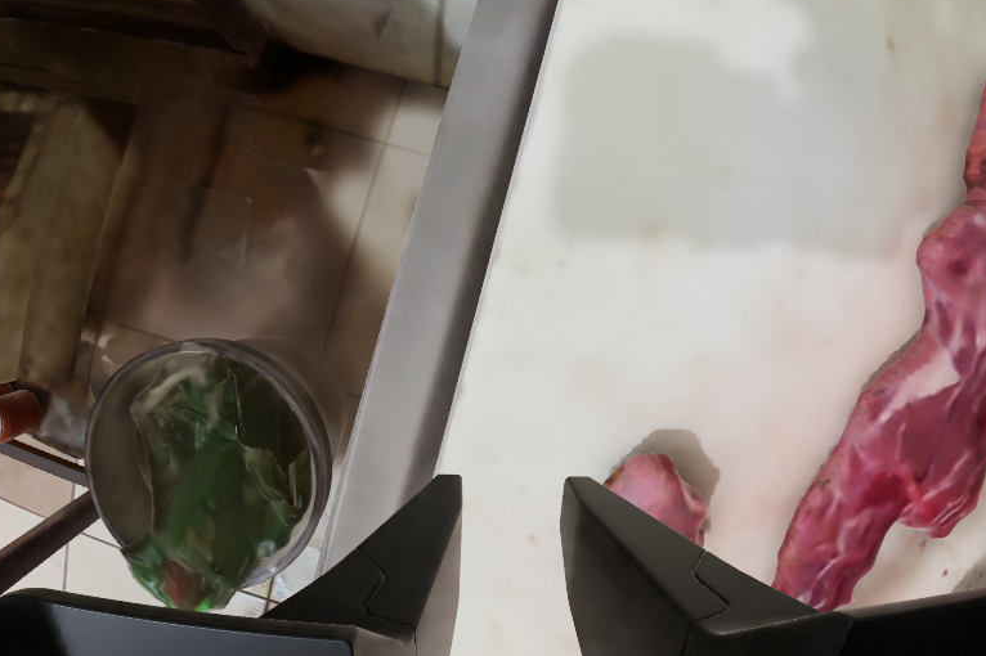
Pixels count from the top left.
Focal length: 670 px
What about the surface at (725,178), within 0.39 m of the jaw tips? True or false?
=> true
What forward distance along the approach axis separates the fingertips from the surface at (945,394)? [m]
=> 0.108 m
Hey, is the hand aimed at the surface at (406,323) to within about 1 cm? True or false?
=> false
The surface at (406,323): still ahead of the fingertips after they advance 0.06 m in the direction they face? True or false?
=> true
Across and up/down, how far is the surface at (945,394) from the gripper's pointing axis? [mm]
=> 189 mm to the right, then 23 mm down
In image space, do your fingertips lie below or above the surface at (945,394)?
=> below
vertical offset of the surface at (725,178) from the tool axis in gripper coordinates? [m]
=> 0.052 m up
